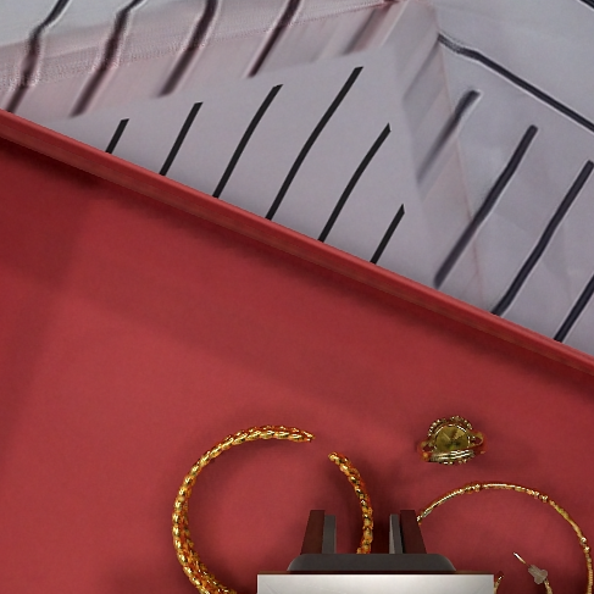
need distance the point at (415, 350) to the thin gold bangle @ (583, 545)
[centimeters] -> 7.7 cm.
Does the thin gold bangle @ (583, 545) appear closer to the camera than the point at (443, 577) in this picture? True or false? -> False.
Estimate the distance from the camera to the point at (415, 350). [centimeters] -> 17.0 cm.
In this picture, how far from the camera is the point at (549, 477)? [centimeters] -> 16.6 cm.
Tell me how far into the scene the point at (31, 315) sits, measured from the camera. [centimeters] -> 18.3 cm.
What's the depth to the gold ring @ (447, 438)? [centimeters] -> 16.4 cm.
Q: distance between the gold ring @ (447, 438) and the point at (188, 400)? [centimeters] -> 7.7 cm.
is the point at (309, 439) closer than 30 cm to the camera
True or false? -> True.
